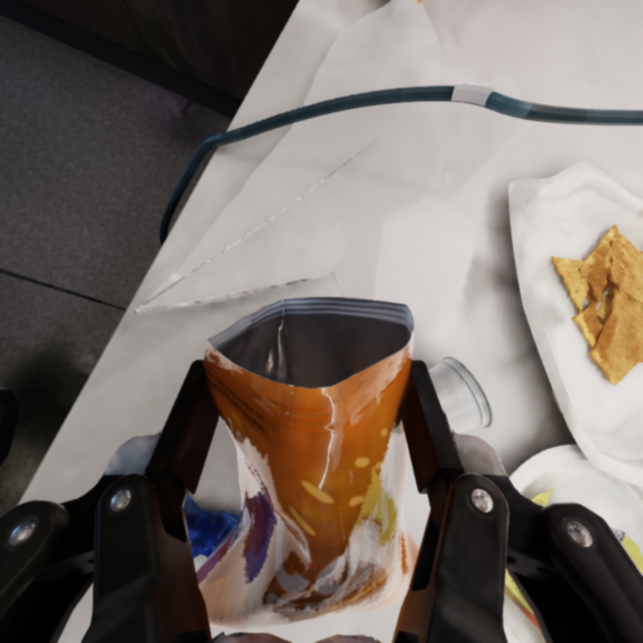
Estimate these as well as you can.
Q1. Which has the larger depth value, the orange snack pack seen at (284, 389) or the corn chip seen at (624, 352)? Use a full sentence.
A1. Of the two, the orange snack pack seen at (284, 389) and the corn chip seen at (624, 352), the farther is the corn chip.

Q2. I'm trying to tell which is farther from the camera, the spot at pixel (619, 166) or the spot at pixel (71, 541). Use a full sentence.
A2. For the spot at pixel (619, 166) versus the spot at pixel (71, 541), the deeper object is the spot at pixel (619, 166).

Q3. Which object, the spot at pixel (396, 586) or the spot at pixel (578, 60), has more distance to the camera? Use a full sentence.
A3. Between the spot at pixel (396, 586) and the spot at pixel (578, 60), the more distant from the lens is the spot at pixel (578, 60).

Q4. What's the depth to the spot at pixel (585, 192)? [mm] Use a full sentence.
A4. The depth of the spot at pixel (585, 192) is 227 mm.

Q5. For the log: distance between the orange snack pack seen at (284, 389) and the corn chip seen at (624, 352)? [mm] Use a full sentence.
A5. distance from the orange snack pack seen at (284, 389) to the corn chip seen at (624, 352) is roughly 295 mm

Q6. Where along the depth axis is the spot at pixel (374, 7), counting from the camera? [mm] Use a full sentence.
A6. In camera coordinates, the spot at pixel (374, 7) has a depth of 251 mm.

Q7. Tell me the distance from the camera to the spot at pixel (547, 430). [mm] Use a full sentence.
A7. The range from the camera to the spot at pixel (547, 430) is 209 mm.

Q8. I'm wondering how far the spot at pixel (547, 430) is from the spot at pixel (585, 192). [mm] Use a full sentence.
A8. Between the spot at pixel (585, 192) and the spot at pixel (547, 430), the distance is 196 mm.

